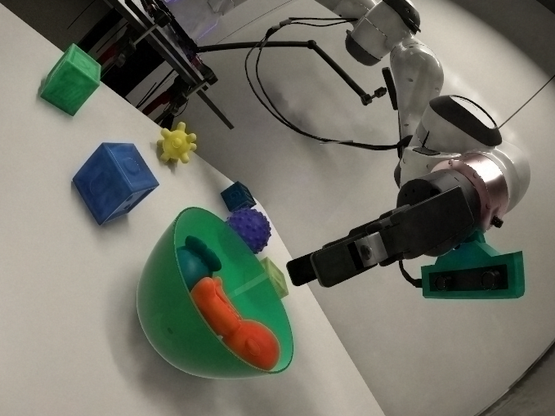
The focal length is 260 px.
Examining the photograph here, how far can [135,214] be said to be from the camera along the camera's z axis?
25.6 cm

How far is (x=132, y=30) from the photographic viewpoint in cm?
33.8

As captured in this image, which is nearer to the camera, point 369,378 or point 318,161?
point 369,378

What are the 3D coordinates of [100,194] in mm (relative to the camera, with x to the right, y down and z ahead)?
(-156, -13, 188)

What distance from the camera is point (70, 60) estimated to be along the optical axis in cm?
17.2

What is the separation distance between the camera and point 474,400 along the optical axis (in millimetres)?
524

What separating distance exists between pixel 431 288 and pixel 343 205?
0.655m

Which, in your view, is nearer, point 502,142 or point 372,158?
point 502,142

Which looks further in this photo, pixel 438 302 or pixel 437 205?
pixel 438 302

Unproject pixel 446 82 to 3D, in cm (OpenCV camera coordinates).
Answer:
(75.3, -56.9, 87.0)

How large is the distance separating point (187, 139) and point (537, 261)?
45.93 inches

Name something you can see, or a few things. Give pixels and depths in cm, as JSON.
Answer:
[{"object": "blue cube", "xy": [126, 176], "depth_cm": 19.2}, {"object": "dark blue block", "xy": [238, 192], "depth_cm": 57.9}, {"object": "green cube", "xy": [76, 81], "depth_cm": 19.2}, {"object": "yellow spiky toy", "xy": [173, 147], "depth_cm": 39.1}]

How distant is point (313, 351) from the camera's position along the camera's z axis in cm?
48.5

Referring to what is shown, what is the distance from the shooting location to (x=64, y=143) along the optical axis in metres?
0.192

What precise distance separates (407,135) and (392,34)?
0.270m

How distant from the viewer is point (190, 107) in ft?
4.294

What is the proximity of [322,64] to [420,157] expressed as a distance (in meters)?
1.069

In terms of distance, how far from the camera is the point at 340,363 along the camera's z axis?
597mm
